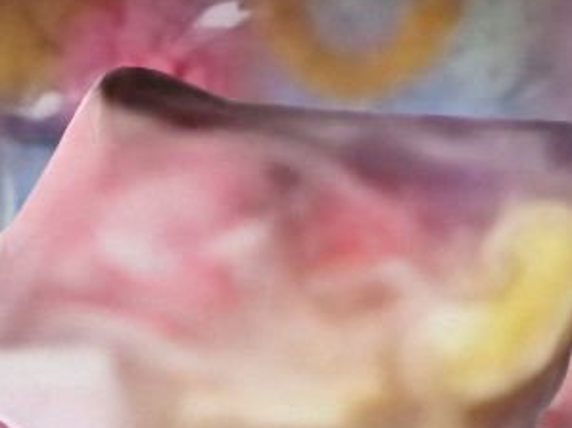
Estimate the true distance between point x=0, y=110 and point x=246, y=102. Answer in a sentence. Point x=0, y=110 and point x=246, y=102 are 0.167m apart.
Give me the range from the camera to point x=498, y=323. Answer in a sentence. Point x=498, y=323 is at a depth of 0.170m.
How far does point x=246, y=102 lie from the point of view of this shot? Answer in a sentence. The distance between the lens and point x=246, y=102 is 0.168m.
Estimate the camera's range to point x=183, y=210. Answer in a sentence. Point x=183, y=210 sits 0.160m from the camera.
Which of these two is further from the camera: point x=313, y=235, point x=0, y=110? Answer in a sentence. Seen from the camera, of point x=313, y=235 and point x=0, y=110 the further one is point x=0, y=110.
Please report the distance between the lens and point x=273, y=171. Answer in a sentence. Seen from the camera, point x=273, y=171 lies at a depth of 0.161m.
